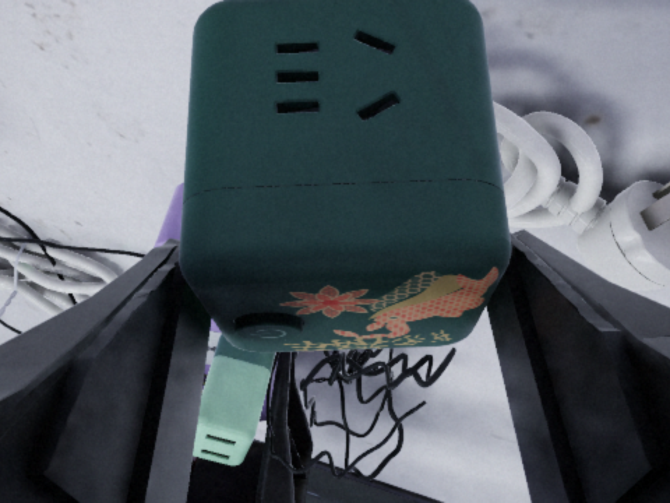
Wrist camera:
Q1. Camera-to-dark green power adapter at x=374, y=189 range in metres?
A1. 0.117 m

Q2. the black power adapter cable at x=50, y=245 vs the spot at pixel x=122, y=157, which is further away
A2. the black power adapter cable at x=50, y=245

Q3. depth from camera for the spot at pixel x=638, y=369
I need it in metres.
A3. 0.088 m

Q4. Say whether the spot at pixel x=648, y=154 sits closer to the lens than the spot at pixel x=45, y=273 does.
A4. yes

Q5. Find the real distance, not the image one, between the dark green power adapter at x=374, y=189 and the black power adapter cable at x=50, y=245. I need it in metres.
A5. 0.326 m

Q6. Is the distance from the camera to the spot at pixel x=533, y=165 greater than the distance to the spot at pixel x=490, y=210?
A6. yes

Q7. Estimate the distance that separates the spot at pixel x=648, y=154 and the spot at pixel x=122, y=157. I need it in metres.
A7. 0.224 m

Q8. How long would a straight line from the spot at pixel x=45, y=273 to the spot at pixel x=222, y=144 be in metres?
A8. 0.346 m

